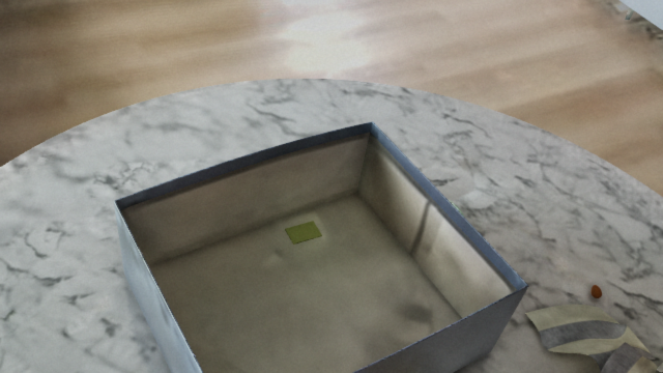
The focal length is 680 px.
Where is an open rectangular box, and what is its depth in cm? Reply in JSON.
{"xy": [401, 262], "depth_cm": 79.4}
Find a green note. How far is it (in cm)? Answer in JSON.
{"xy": [300, 235], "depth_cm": 80.3}
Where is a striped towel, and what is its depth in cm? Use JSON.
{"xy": [570, 327], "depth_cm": 74.5}
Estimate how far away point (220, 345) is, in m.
0.69
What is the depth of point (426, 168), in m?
0.93
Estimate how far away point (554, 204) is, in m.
0.90
